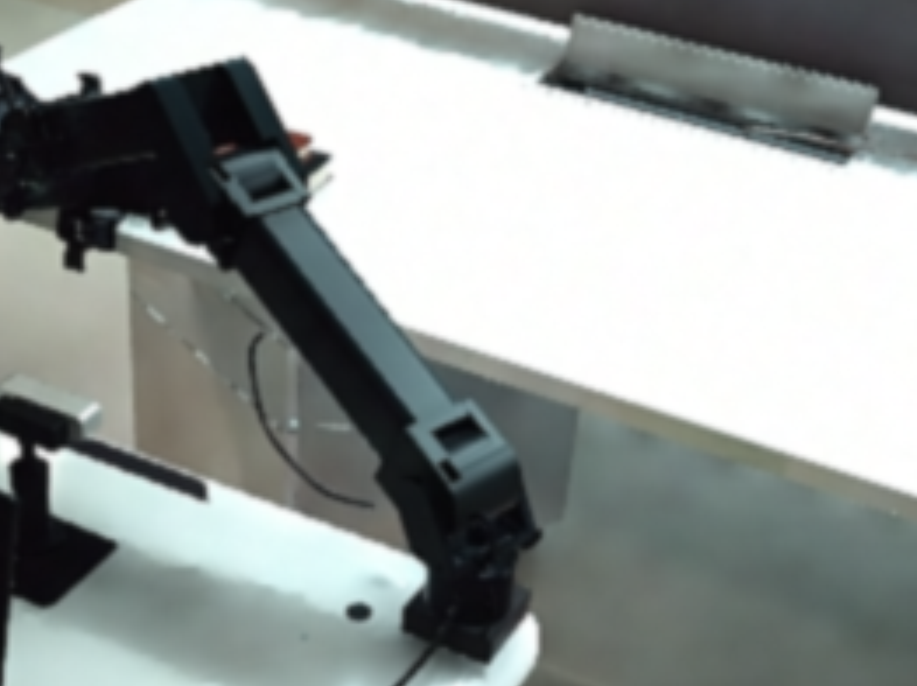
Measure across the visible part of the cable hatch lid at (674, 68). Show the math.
Physical span ≈ 36.9 cm
Endpoints: (567, 42), (871, 118)
Span in pixels = √((871 - 567)² + (118 - 42)²) = 313 px
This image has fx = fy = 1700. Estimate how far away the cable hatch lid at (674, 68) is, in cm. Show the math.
Distance = focal length × physical span / span in pixels = 1700 × 36.9 / 313 = 200.4 cm
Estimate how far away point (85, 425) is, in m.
1.154
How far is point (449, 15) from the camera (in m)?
2.107
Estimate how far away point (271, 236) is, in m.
1.147
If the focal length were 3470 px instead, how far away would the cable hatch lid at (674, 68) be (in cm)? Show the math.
Distance = focal length × physical span / span in pixels = 3470 × 36.9 / 313 = 409.1 cm
